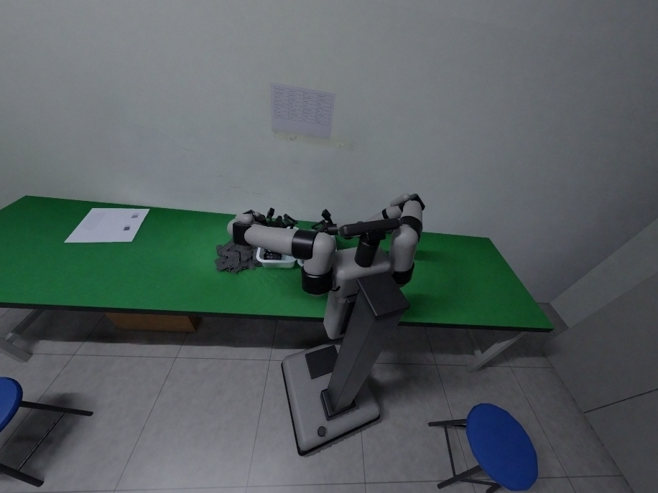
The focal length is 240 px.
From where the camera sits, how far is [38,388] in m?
1.482

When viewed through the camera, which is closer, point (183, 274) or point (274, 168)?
point (183, 274)

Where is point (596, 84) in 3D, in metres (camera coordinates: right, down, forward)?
(1.258, -0.764, 1.034)

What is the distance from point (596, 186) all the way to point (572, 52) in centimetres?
89.6

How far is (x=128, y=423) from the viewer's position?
140.3cm

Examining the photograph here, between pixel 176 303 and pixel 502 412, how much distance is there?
1.627 m

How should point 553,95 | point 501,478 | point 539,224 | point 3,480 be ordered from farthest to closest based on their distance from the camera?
1. point 539,224
2. point 3,480
3. point 553,95
4. point 501,478

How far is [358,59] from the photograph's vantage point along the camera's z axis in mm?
1003

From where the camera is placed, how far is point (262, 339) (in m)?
1.791

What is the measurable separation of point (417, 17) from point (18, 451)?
8.857 ft

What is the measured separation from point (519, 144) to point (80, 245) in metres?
2.366

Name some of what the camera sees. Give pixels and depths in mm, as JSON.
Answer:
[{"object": "white paper sheet", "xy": [110, 226], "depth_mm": 1402}]

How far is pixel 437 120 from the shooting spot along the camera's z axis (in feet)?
3.821

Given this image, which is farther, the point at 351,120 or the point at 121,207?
the point at 121,207

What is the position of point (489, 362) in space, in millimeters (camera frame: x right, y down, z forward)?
(1242, 879, 1825)

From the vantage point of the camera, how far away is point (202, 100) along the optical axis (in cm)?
113.2

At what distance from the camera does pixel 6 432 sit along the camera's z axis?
1.343m

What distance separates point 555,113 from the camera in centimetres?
112.6
